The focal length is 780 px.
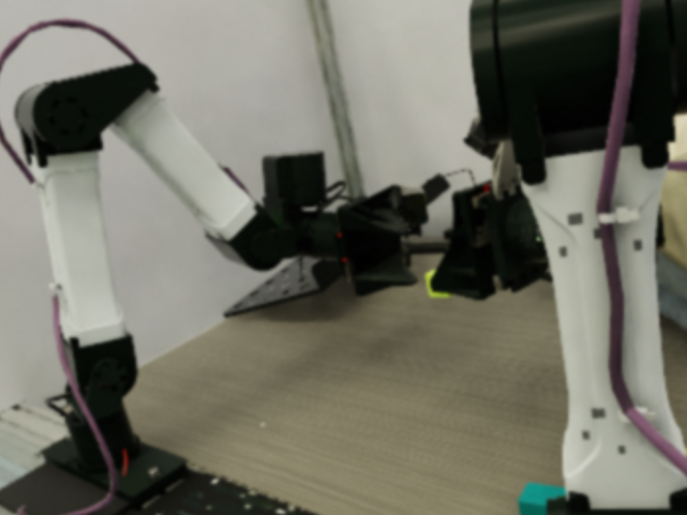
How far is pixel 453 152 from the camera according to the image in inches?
54.90

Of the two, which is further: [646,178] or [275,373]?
[275,373]

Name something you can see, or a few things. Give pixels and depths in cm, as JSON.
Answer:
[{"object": "black stand", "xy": [322, 273], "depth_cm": 112.8}]

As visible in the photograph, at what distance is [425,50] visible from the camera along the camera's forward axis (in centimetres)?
135.7

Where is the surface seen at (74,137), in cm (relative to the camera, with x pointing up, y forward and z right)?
(11.4, 75.7, -25.6)

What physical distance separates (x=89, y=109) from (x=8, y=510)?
434 millimetres

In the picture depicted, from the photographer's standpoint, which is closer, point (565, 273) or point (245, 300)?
point (565, 273)

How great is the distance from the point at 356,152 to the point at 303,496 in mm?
908

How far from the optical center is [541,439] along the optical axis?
75.2 cm

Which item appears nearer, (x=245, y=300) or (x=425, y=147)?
(x=245, y=300)

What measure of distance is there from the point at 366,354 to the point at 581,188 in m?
0.71

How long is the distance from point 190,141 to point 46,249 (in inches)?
16.25

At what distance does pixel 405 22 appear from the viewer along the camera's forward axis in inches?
53.71

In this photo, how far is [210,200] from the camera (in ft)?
2.82

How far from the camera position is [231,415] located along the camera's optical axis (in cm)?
94.5

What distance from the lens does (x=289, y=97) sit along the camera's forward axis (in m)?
1.45

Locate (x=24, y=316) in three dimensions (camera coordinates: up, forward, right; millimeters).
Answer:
(-84, 1120, -450)

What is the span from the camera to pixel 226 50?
134.2 cm
